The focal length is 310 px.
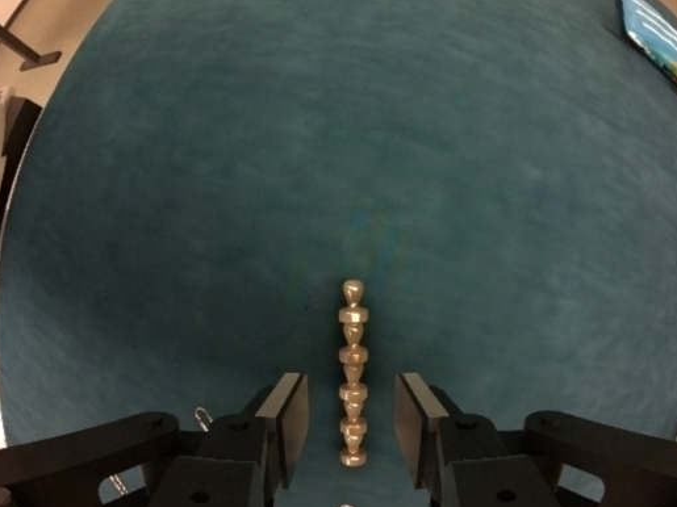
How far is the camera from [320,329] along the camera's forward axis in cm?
12.5

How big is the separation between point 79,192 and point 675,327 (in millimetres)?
394

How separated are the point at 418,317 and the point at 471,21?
0.558 ft

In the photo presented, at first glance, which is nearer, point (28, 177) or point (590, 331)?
point (590, 331)

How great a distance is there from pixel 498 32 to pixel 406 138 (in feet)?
0.339

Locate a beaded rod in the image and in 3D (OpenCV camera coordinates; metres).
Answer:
(359, 392), at (0.008, 0.054, 0.111)

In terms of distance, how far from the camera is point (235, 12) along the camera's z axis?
0.140 metres

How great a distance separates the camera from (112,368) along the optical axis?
0.127 meters

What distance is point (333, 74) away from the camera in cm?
13.3

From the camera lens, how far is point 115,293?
0.426 ft

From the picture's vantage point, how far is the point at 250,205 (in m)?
0.130

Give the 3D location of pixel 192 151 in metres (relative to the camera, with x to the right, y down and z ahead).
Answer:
(-0.071, -0.049, 0.133)

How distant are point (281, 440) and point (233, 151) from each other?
4.72 inches

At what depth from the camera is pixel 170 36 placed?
0.141 meters

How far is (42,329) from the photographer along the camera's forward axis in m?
0.131

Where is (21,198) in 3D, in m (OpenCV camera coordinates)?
(-0.235, -0.039, 0.139)
